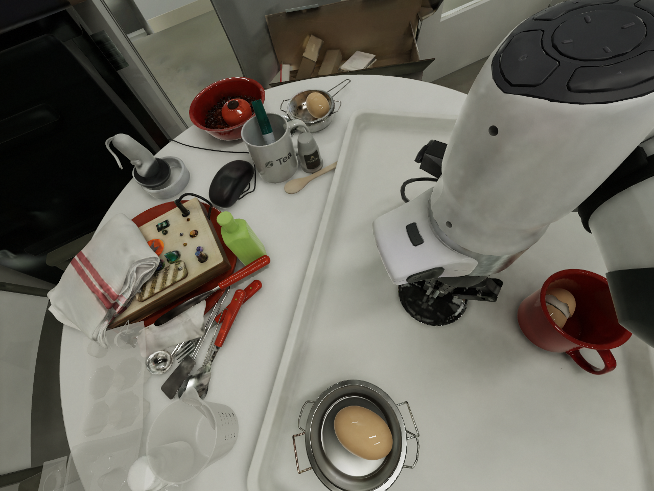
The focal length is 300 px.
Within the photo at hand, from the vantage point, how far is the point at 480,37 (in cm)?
159.0

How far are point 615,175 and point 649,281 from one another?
5.8 cm

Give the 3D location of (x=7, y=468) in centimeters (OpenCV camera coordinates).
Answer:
(-66.3, 46.3, 62.3)

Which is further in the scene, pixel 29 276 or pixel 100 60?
pixel 29 276

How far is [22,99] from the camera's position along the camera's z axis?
25.74 inches

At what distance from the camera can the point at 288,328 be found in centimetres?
45.6

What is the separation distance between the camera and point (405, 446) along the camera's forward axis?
0.953 ft

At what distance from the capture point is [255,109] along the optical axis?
51.2cm

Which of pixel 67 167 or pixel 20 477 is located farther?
pixel 67 167

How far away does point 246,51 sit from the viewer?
0.853 metres

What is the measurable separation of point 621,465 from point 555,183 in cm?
39.6

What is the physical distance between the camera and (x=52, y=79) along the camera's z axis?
2.127ft

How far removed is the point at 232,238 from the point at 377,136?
1.162 ft

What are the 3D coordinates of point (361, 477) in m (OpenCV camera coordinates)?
(0.036, 0.244, 0.316)

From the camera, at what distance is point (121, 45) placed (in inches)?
37.75

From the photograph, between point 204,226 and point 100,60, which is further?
point 100,60

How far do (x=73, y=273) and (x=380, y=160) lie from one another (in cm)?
55.8
